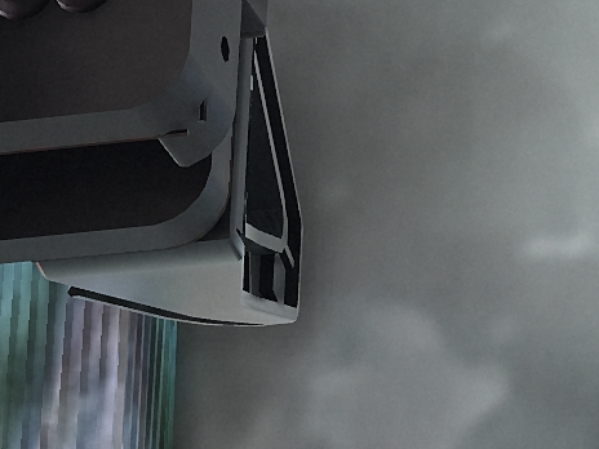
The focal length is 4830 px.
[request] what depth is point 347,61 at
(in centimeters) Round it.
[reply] 56 centimetres
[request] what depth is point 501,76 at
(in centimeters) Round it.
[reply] 56 centimetres
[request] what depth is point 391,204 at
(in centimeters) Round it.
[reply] 55 centimetres
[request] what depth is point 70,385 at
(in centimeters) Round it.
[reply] 54 centimetres
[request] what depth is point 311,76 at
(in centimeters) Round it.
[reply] 56 centimetres
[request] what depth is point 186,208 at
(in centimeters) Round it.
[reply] 45 centimetres
